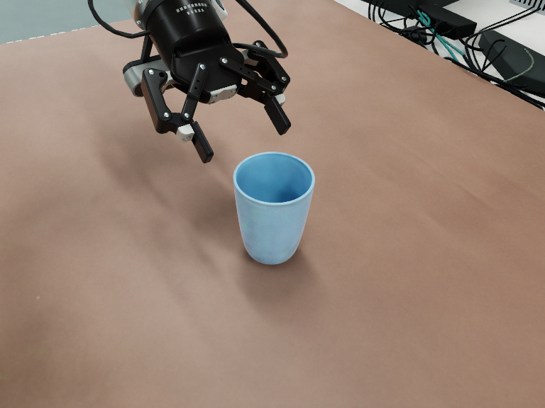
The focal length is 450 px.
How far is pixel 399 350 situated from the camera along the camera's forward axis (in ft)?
1.39

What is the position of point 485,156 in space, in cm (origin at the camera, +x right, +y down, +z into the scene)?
(30.5, -6.9, 64.7)

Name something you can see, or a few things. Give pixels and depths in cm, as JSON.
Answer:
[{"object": "blue cup", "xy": [269, 208], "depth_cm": 41.2}]

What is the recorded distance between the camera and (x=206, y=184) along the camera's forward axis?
583mm

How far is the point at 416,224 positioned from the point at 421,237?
0.02 meters

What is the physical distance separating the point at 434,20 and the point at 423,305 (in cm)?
73.7

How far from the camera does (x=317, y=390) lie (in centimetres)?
39.4

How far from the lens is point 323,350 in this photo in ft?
1.38

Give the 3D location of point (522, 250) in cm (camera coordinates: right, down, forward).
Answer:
(28.7, 5.3, 51.9)

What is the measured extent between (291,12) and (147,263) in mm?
739

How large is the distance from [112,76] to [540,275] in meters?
0.70

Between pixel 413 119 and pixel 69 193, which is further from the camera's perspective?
pixel 413 119

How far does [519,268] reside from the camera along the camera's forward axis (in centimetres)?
50.0

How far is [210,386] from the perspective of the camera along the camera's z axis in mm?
393

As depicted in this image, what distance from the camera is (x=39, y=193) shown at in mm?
561

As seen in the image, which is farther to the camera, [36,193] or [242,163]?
[36,193]

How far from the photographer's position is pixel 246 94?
1.611 ft

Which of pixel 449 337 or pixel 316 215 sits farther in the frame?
pixel 316 215
